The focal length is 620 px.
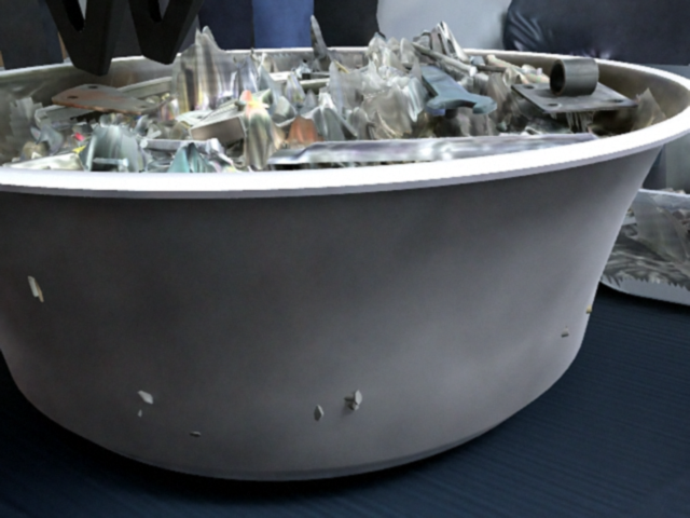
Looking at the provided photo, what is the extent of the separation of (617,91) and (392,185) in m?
0.179

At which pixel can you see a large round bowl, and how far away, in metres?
(250, 298), 0.133 metres

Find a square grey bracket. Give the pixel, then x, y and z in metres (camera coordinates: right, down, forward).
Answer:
(581,83), at (0.088, -0.065, 0.230)

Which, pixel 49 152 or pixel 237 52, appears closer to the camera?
pixel 49 152

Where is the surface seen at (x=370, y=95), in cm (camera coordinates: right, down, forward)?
(1.0, -6.6, 25.0)

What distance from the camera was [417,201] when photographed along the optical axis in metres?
0.122

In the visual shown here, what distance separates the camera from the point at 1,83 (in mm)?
267

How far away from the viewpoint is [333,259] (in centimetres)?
12.8

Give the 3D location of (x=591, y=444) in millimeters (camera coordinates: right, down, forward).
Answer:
(78, 59, 197)

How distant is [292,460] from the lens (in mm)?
161

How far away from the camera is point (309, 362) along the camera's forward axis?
5.70 inches

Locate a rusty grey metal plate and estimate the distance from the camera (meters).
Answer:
[118,104], 0.250 meters

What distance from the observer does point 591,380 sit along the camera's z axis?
228mm

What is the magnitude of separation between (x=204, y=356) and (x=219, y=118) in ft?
0.348

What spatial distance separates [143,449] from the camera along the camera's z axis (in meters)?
0.167

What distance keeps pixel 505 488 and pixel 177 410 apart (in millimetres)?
96

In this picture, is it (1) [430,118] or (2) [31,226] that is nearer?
(2) [31,226]

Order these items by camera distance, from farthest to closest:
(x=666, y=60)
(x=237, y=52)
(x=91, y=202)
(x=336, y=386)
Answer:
1. (x=666, y=60)
2. (x=237, y=52)
3. (x=336, y=386)
4. (x=91, y=202)

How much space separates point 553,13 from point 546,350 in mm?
1499

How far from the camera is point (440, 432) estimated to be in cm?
16.8
